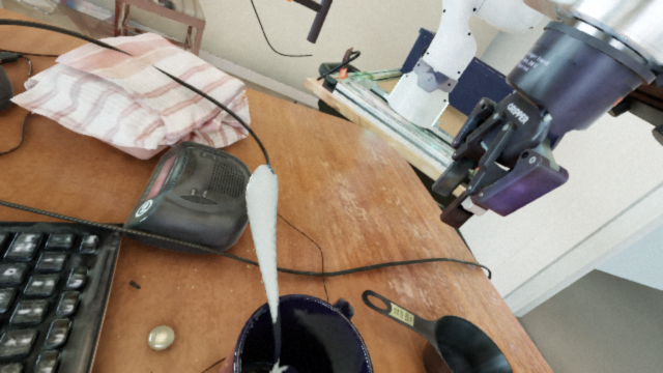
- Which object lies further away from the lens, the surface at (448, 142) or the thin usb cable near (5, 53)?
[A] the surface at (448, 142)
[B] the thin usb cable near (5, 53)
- [A]
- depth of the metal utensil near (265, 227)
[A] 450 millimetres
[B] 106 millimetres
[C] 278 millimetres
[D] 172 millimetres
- [D]
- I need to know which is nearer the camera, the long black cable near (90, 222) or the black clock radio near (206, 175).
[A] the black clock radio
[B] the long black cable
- [B]
